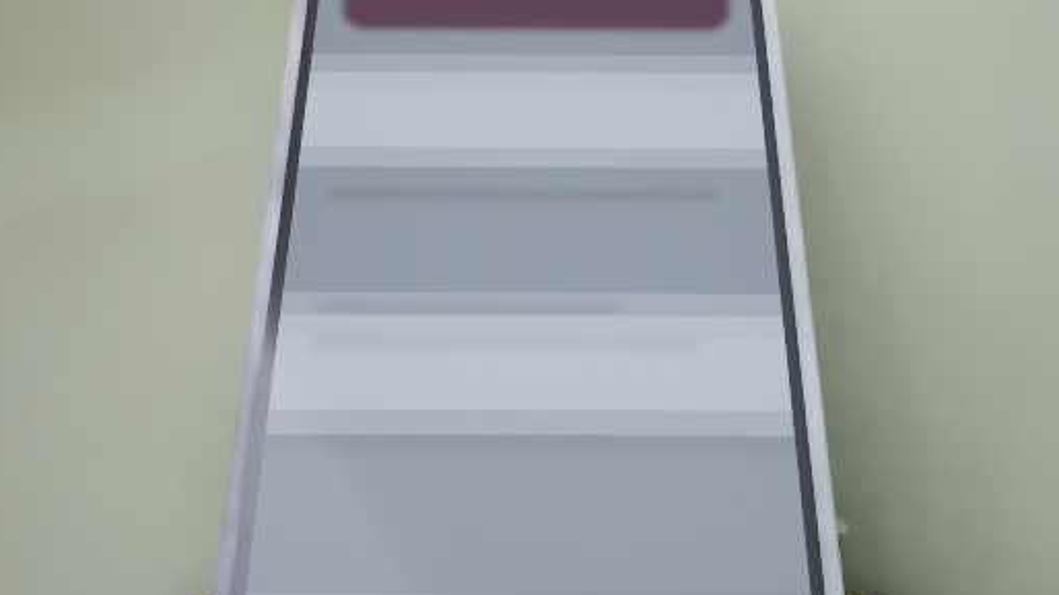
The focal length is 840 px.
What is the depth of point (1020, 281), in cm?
18.8
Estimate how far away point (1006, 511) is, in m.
0.171
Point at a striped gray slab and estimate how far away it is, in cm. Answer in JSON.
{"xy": [522, 264], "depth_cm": 11.5}
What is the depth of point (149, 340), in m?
0.185
